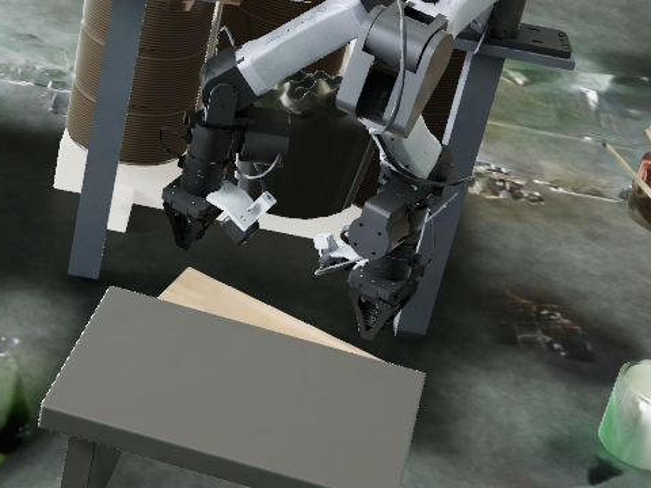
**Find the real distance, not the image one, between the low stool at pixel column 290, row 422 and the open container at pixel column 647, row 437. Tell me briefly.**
About 0.59 metres.

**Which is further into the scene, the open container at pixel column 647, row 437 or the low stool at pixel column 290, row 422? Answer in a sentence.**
My answer is the open container.

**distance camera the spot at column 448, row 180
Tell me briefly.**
2.09 metres from the camera.

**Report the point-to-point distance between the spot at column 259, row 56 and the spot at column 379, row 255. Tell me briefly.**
About 0.30 metres.

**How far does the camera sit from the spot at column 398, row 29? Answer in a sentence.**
The spot at column 398, row 29 sits about 1.87 metres away.

